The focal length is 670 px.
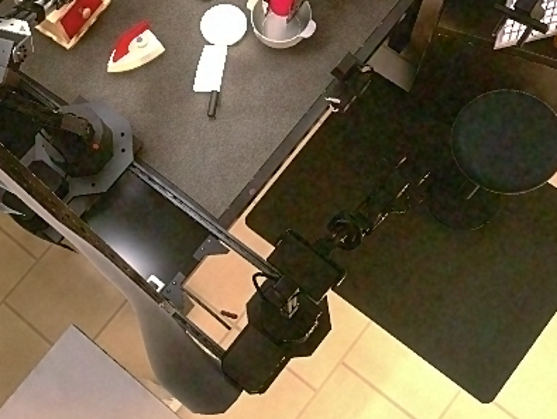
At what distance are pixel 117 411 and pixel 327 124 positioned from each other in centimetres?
125.7

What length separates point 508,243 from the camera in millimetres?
2115

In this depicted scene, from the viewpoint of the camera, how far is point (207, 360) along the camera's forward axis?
4.139ft

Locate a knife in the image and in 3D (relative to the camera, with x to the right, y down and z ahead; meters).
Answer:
(212, 54), at (-0.143, -0.334, 1.454)

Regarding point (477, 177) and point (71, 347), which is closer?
point (71, 347)

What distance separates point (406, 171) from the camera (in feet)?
7.17

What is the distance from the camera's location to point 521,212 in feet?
7.03

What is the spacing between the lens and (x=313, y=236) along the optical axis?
6.967 feet

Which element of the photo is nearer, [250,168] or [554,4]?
[250,168]

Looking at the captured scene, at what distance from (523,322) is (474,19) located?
88.4 cm

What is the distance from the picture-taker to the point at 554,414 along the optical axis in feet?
6.47

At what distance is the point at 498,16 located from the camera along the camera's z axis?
1.77 metres

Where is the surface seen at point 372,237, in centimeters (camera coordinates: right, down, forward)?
(28.9, 8.8, 212.2)

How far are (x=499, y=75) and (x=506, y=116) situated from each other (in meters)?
0.20

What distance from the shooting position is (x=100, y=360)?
130.4cm

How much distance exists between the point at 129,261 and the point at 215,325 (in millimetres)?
764

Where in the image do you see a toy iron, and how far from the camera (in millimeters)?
[121, 59], 1427 millimeters

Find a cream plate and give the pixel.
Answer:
(229, 20)

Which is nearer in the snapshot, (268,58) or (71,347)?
(71,347)

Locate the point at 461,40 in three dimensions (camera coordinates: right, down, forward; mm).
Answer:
(464, -431, 1788)
